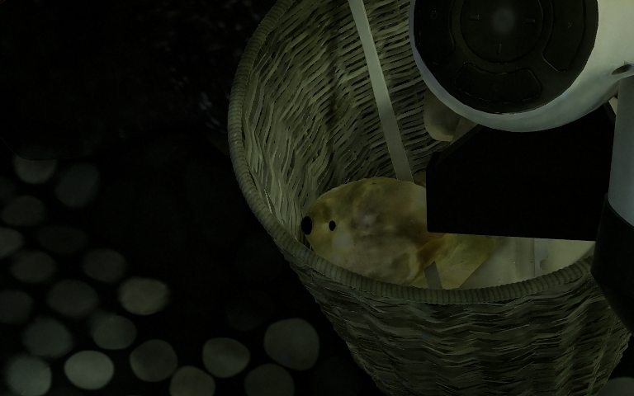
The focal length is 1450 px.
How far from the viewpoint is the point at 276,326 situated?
1.040m

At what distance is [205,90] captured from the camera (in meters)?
1.062

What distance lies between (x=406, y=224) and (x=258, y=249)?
232 millimetres

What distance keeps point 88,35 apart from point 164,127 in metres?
0.088

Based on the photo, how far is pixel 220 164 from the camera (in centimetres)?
106.0

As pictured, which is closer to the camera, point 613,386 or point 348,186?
point 348,186

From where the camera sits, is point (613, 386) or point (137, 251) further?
point (137, 251)

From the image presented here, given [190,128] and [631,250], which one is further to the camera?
[190,128]

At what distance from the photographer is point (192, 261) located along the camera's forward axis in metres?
1.076

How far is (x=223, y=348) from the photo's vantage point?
3.359 feet

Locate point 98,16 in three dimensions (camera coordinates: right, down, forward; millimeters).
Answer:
(-161, -134, 1070)

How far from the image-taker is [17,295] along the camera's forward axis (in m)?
1.030

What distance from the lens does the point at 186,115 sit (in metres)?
1.079

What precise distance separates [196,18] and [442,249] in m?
0.280

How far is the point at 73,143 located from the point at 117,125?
0.039 m

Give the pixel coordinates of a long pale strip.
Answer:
[385, 115]

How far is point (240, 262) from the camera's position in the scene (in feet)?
3.557

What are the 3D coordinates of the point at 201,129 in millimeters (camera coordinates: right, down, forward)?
(-86, -51, 1087)
